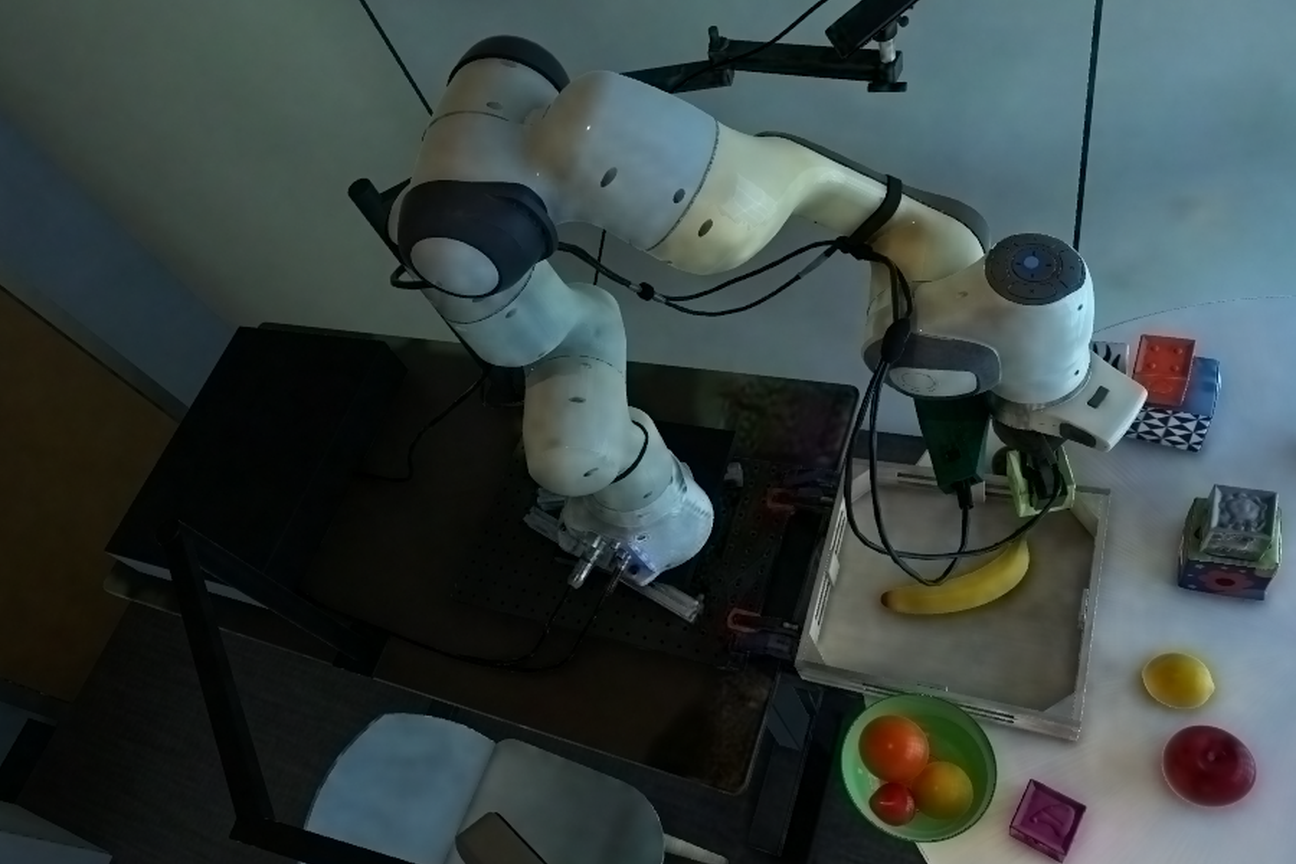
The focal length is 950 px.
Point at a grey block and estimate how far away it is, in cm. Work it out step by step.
Pixel: (1229, 520)
Endpoints: (1233, 555), (1242, 488)
Apparent size = sqrt((1242 - 1233)**2 + (555 - 488)**2) = 68 px
Real size ~ 7.1 cm
Depth = focal length * real size / apparent size = 950 * 7.1 / 68 = 99.2 cm
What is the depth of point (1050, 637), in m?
1.072
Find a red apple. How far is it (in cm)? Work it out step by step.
Pixel: (1226, 768)
Endpoints: (1209, 726), (1209, 807)
Apparent size = 807 - 726 = 81 px
Real size ~ 7.6 cm
Depth = focal length * real size / apparent size = 950 * 7.6 / 81 = 89.1 cm
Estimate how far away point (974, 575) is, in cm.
110.0
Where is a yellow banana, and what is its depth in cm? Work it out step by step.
Pixel: (1017, 558)
Endpoints: (902, 611), (1029, 558)
Apparent size = sqrt((1029 - 902)**2 + (611 - 558)**2) = 138 px
Real size ~ 15.6 cm
Depth = focal length * real size / apparent size = 950 * 15.6 / 138 = 107.4 cm
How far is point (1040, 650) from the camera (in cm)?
106.9
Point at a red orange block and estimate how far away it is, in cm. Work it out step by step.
Pixel: (1161, 382)
Endpoints: (1155, 402), (1168, 337)
Apparent size = sqrt((1168 - 1155)**2 + (402 - 337)**2) = 66 px
Real size ~ 7.4 cm
Depth = focal length * real size / apparent size = 950 * 7.4 / 66 = 106.5 cm
